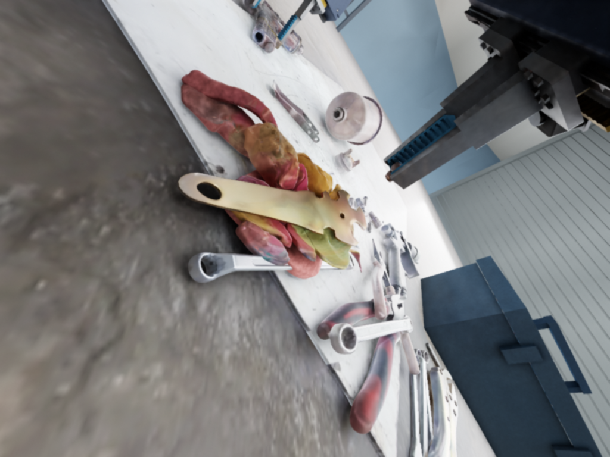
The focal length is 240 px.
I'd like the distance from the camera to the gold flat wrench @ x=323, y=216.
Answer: ~19.7 cm
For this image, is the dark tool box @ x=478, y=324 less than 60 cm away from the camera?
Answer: yes
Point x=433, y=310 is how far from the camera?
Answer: ~46.9 cm
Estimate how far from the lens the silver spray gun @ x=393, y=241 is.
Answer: ~42.2 cm
